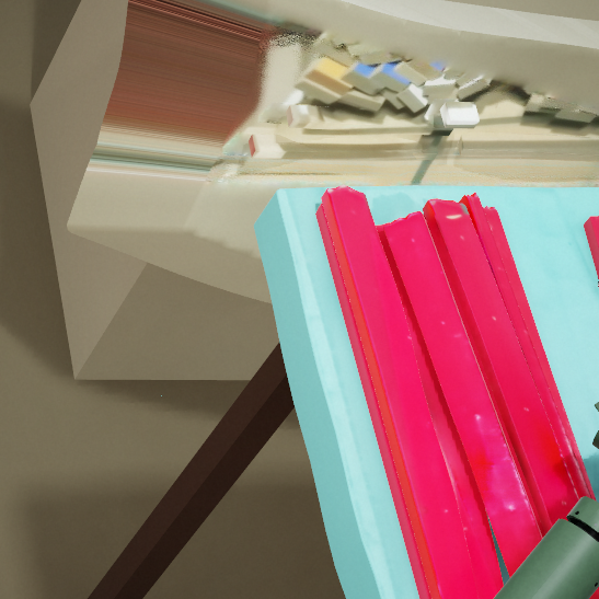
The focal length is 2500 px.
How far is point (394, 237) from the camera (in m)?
2.490
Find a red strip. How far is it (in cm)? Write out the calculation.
Location: (522, 527)
Edge pixels: (445, 400), (486, 385)
Span in the image = sqrt((486 - 445)^2 + (400 - 385)^2) = 44 px
Real span: about 4.2 cm
Depth = focal length * real span / span in the image = 2500 * 4.2 / 44 = 238.6 cm
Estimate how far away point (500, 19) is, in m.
2.995
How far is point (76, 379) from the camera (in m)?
3.512
